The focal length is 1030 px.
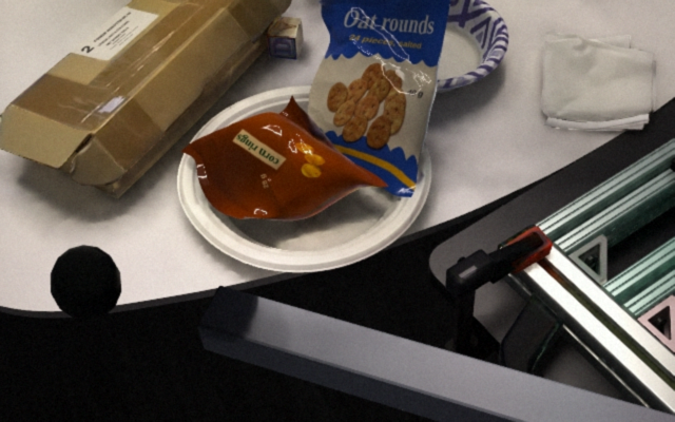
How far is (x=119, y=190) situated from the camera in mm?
930

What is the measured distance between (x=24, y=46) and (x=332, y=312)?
0.848 metres

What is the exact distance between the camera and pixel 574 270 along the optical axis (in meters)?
0.816

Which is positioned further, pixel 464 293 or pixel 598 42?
pixel 598 42

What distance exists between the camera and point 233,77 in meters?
1.021

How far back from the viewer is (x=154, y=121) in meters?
0.916

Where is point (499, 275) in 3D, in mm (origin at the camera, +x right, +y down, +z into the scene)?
(126, 50, 802)

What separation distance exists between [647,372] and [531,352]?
8.5cm

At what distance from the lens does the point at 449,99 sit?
100.1cm

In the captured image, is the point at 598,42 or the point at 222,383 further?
the point at 222,383

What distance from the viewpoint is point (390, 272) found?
1.829 meters

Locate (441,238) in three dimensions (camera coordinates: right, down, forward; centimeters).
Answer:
(18.9, 5.1, 187.4)

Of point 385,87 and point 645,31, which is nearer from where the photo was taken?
point 385,87

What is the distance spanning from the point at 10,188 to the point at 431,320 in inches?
37.80

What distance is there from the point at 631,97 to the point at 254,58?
372 mm

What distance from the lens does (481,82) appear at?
3.327 feet

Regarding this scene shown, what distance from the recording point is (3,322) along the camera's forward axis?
1789 mm

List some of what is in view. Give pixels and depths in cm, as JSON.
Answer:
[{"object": "orange-brown snack bag", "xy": [256, 167], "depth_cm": 87.7}, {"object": "white napkin", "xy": [605, 73], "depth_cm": 100.2}, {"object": "small block", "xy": [288, 40], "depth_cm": 102.5}]
